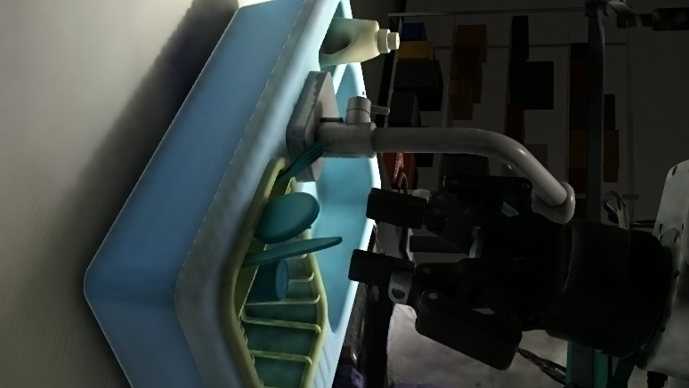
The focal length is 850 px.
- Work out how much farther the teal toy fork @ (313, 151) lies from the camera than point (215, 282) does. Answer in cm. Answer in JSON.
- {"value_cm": 10.4}
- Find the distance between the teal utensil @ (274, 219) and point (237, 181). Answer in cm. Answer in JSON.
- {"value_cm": 3.2}
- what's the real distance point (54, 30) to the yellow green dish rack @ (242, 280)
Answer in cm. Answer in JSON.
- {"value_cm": 18.3}
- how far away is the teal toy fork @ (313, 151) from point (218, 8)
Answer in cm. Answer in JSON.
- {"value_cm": 20.8}
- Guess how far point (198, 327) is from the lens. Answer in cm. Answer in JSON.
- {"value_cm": 46.8}
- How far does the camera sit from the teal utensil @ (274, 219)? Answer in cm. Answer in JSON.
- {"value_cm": 52.4}
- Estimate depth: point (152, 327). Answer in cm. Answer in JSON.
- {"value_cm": 51.3}
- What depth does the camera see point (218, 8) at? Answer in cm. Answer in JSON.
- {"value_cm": 72.1}
